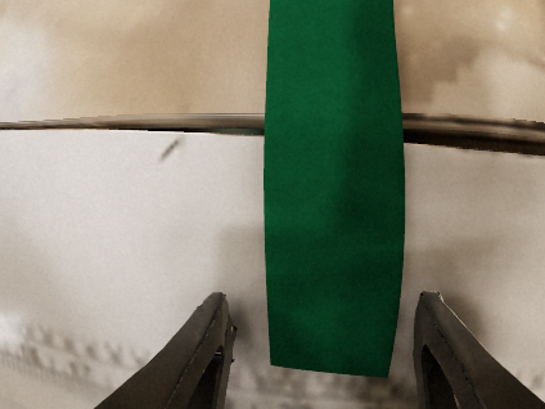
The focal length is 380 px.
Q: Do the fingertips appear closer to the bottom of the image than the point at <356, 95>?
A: Yes
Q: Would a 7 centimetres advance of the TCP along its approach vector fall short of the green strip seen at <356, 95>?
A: No
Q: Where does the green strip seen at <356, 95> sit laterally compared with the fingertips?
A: Right 0.8 centimetres
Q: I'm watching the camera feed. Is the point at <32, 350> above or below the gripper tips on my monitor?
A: Below
